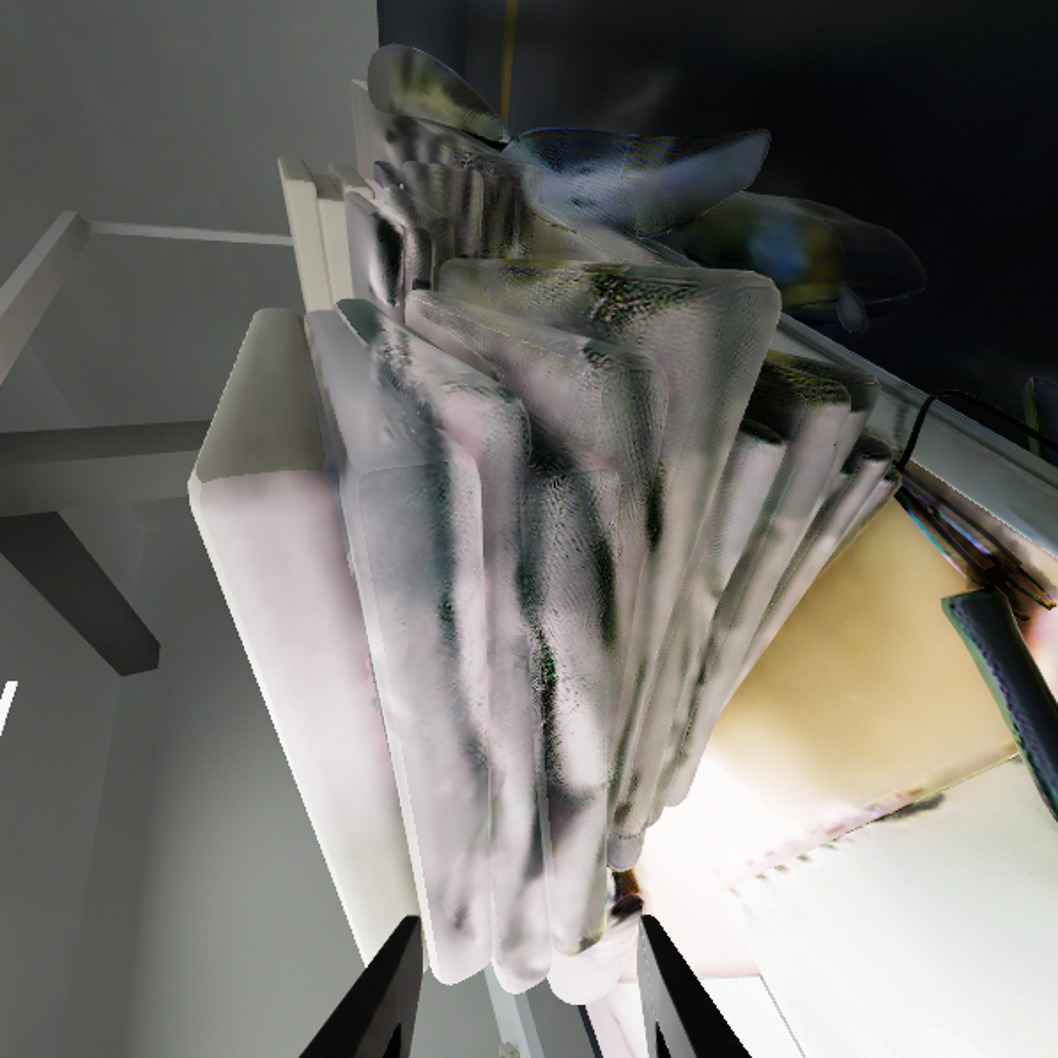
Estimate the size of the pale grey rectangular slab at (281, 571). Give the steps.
Actual span ≈ 28.4 cm
Edge pixels: (238, 355), (355, 942)
Span in the image = √((355 − 238)² + (942 − 355)²) = 599 px
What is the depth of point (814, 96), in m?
0.904
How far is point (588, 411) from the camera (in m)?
0.166
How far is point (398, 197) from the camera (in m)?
0.735
